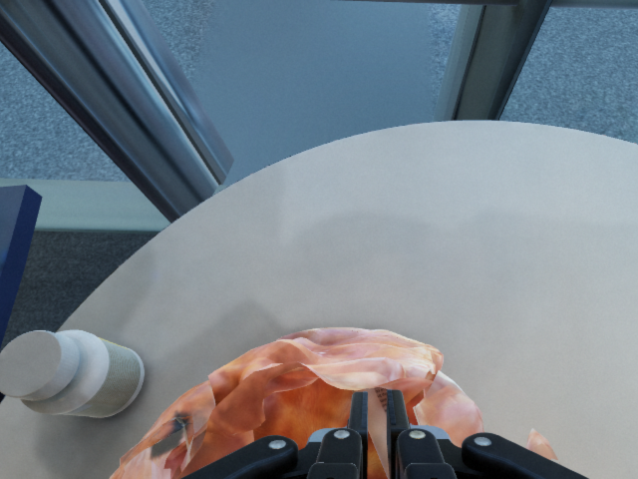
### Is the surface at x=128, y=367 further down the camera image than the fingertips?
No.

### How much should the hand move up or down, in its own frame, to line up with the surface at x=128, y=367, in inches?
1.0 inches down.

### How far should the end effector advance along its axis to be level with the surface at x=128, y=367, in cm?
14.4 centimetres.

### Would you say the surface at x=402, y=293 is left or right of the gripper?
Right.

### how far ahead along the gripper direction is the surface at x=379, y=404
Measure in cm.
12.8 centimetres.

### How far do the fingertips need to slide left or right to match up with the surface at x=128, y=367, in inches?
7.4 inches to the left.

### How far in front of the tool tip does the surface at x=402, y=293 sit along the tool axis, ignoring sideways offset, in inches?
8.1 inches.

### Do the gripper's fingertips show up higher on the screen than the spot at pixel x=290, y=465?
Yes.

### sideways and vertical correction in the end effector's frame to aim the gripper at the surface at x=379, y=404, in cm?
0.3 centimetres to the right, then 4.8 centimetres down.

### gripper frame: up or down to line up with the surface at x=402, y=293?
Up.

